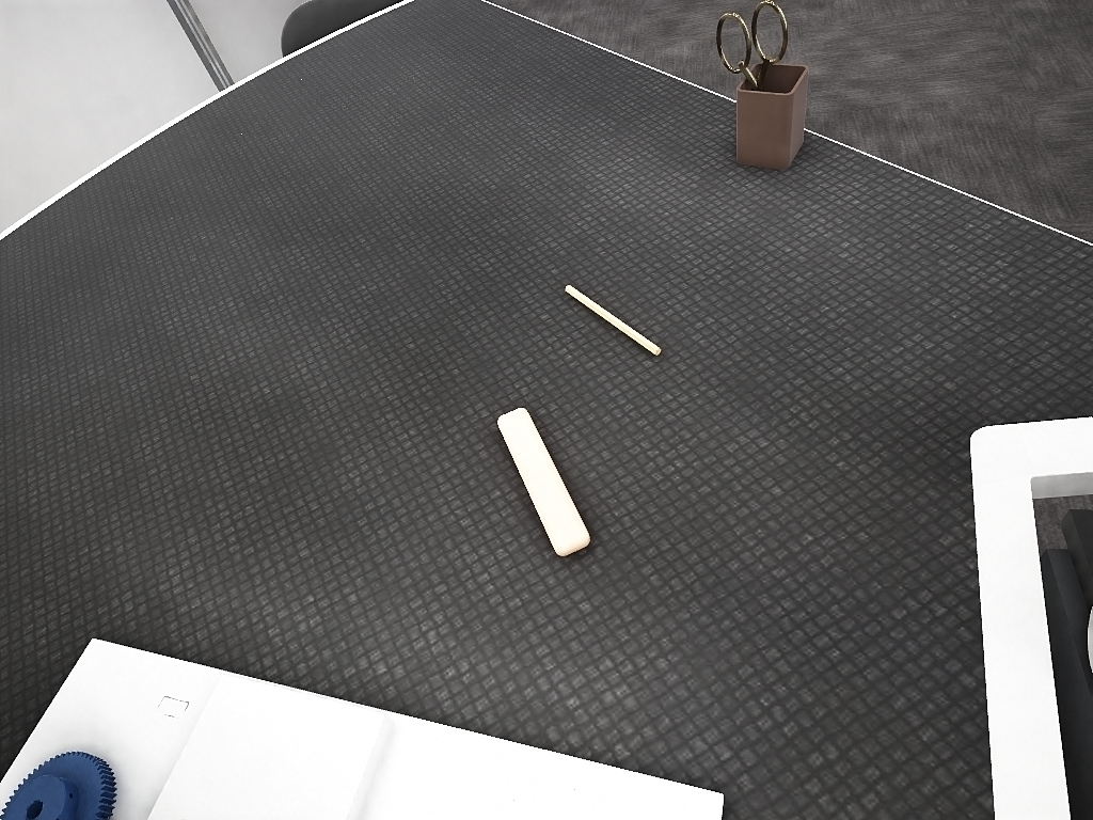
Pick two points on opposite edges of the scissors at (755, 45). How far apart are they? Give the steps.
Physical size ≈ 5.4 cm
Opposite edges: (717, 45), (786, 45)
Size in pixels = 786 - 717 = 69 px
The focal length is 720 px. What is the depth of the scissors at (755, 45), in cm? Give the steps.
Distance = focal length · physical size / size in pixels = 720 · 5.4 / 69 = 56.3 cm
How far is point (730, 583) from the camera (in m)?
0.39
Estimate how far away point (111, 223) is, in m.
0.79
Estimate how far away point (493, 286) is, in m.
0.59
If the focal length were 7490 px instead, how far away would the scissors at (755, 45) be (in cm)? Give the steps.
Distance = focal length · physical size / size in pixels = 7490 · 5.4 / 69 = 586.2 cm
